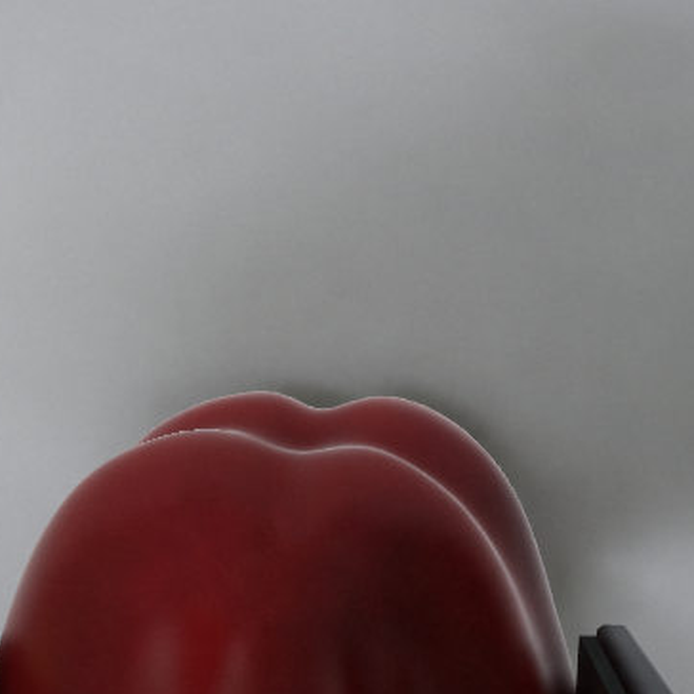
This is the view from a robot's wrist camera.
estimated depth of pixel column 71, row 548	141 mm
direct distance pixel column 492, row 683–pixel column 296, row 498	30 mm
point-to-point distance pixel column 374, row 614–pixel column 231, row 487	23 mm
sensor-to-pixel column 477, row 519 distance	154 mm
